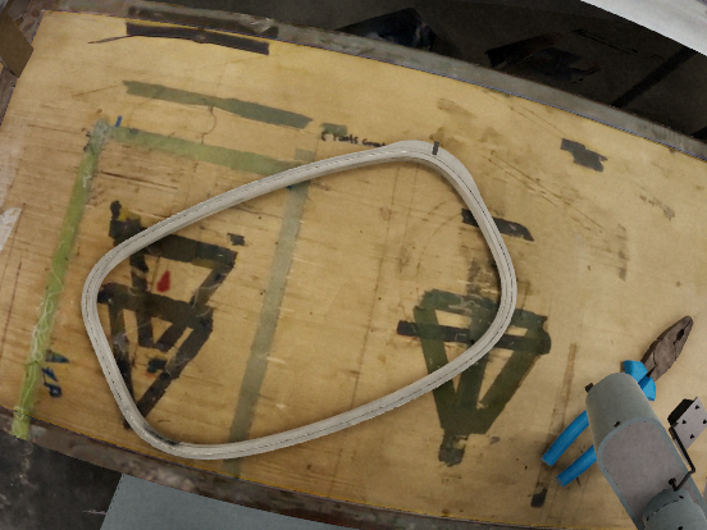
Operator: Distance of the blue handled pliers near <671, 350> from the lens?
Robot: Approximately 0.497 m
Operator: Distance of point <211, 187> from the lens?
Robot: Approximately 0.471 m
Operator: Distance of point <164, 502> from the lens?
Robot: Approximately 0.841 m
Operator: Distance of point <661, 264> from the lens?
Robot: Approximately 0.521 m
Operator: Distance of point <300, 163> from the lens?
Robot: Approximately 0.484 m
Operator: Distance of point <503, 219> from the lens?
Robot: Approximately 0.502 m
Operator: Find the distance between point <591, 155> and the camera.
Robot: Approximately 0.524 m
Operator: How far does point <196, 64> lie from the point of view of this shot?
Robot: Approximately 0.484 m
